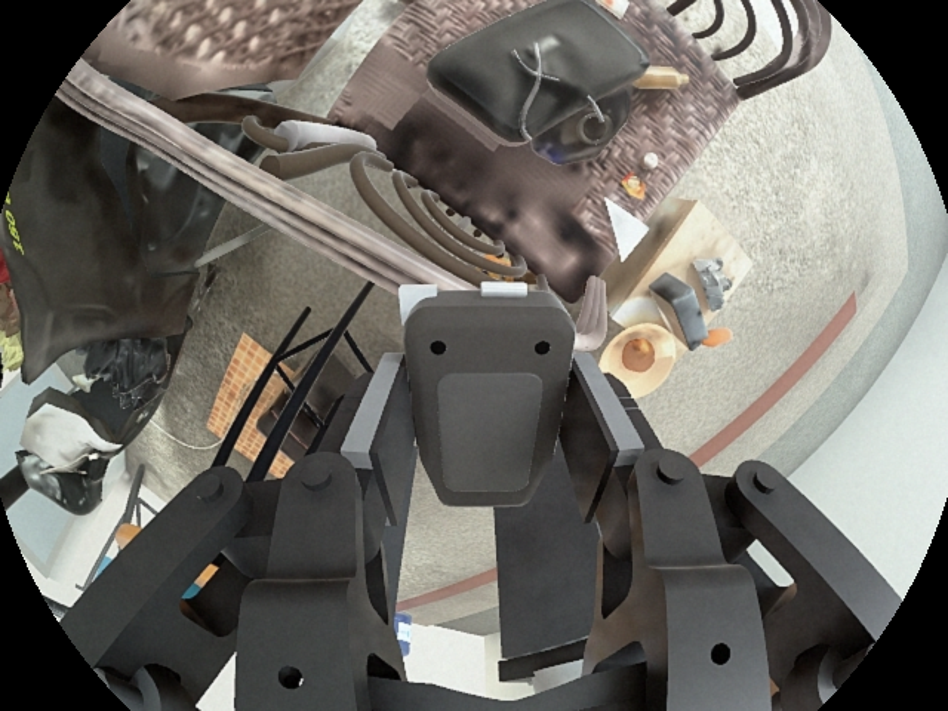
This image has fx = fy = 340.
My camera shows the dark grey-green case located at (x=462, y=79); should I move up or down in this frame to point straight at it? -> Up.
How far forward, along the gripper's axis, is the dark grey-green case located at (x=462, y=79) from the tips of the jaws? -> 33.4 cm.
How far is the dark grey-green case located at (x=462, y=79) displaced sideways from the gripper fingers? -> 1.6 cm to the left.
